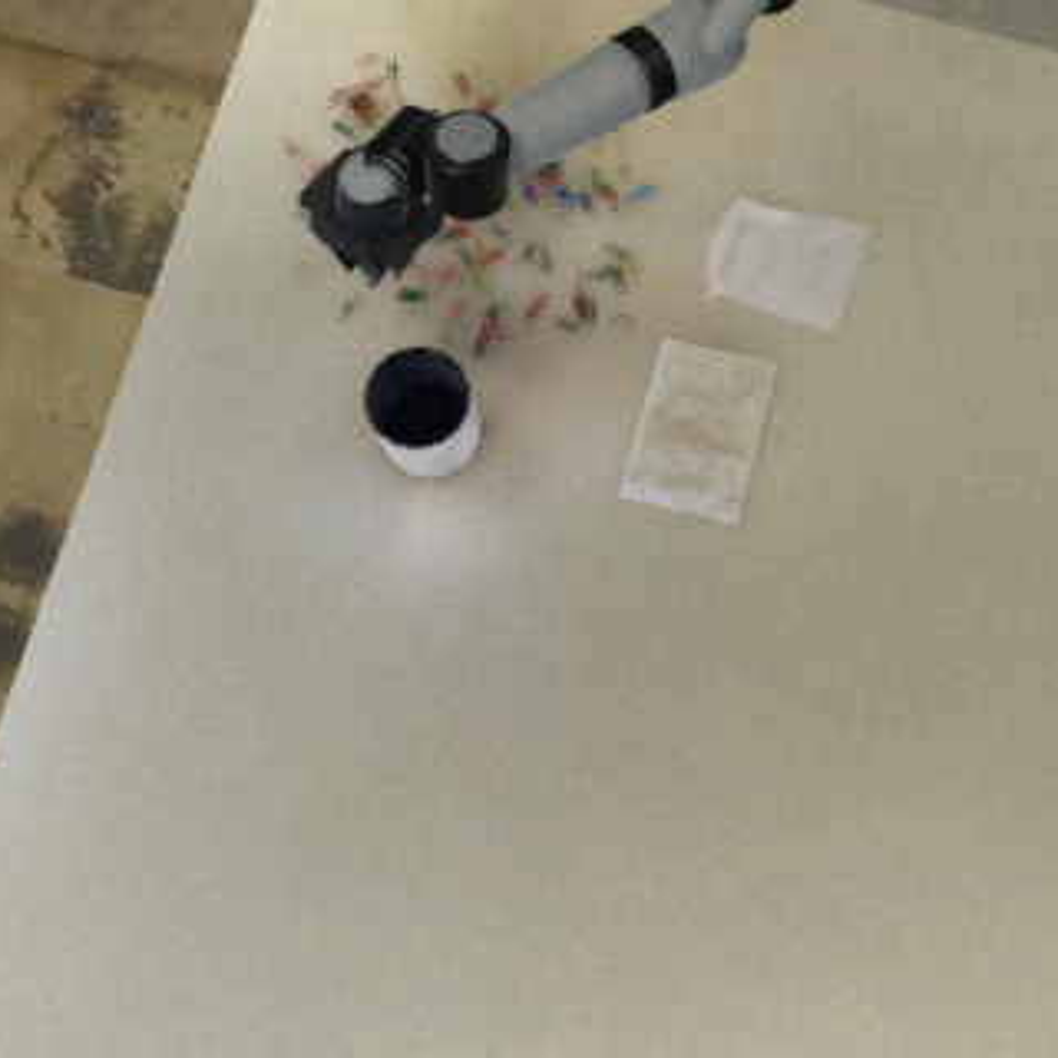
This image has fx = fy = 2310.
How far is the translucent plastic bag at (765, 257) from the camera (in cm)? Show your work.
True size ≈ 12.5 cm
Endpoints: (711, 244), (852, 279)
Size in pixels = sqrt((852 - 711)^2 + (279 - 244)^2) = 145 px
Distance = focal length * true size / size in pixels = 2310 * 12.5 / 145 = 199.1 cm
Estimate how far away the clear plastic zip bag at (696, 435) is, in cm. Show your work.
True size ≈ 14.1 cm
Endpoints: (678, 508), (718, 350)
Size in pixels = sqrt((718 - 678)^2 + (508 - 350)^2) = 163 px
Distance = focal length * true size / size in pixels = 2310 * 14.1 / 163 = 199.8 cm
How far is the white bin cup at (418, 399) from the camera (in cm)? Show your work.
True size ≈ 11.4 cm
Endpoints: (395, 353), (454, 472)
Size in pixels = sqrt((454 - 395)^2 + (472 - 353)^2) = 133 px
Distance = focal length * true size / size in pixels = 2310 * 11.4 / 133 = 198.0 cm
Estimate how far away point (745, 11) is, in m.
1.740
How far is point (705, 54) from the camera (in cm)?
174.8
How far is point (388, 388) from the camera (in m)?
1.914
